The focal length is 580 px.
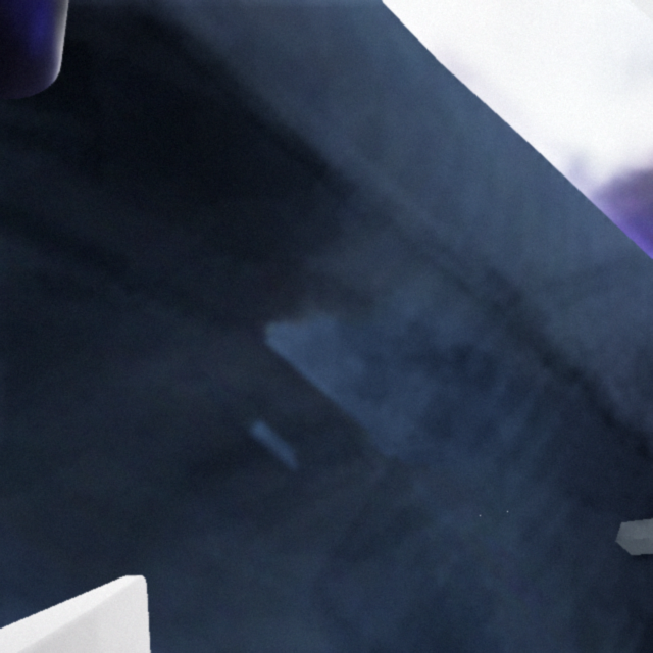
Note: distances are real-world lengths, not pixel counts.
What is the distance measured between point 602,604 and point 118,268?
0.977 m

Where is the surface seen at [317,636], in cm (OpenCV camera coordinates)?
(-1.2, 42.8, 80.7)

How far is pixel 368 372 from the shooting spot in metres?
1.003

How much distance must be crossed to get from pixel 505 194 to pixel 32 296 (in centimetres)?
99.0

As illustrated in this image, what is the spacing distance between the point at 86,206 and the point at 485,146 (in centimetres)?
89.5

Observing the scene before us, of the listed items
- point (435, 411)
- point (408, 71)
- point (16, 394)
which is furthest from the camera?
point (408, 71)

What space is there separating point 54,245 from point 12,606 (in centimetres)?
49.7

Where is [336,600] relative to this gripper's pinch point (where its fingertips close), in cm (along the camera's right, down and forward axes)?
(0.2, 35.1, 75.4)

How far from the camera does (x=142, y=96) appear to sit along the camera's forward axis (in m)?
1.054

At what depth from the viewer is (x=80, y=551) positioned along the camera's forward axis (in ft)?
2.435

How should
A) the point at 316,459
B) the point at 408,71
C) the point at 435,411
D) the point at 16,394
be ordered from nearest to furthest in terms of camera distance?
1. the point at 16,394
2. the point at 316,459
3. the point at 435,411
4. the point at 408,71

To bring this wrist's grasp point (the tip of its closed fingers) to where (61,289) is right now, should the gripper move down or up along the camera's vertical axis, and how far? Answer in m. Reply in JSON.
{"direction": "up", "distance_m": 0.096}

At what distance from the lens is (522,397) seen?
3.632ft

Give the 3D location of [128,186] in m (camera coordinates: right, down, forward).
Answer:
(-0.330, -0.234, 0.972)

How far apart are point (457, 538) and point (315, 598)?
0.259 m

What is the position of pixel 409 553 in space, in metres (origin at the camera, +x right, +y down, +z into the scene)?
(0.129, 0.351, 0.903)

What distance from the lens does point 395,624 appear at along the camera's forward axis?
33.55 inches

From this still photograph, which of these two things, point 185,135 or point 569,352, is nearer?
point 185,135

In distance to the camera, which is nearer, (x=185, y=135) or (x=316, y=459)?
(x=316, y=459)

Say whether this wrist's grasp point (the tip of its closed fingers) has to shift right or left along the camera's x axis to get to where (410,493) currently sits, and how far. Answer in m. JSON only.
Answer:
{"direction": "right", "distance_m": 0.124}

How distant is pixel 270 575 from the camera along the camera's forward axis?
0.815 m

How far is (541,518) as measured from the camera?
1016 mm

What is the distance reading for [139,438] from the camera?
2.698ft

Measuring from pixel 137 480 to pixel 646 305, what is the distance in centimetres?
116.8

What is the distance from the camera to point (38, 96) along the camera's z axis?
0.976m

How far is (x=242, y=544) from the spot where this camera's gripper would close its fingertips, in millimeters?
794
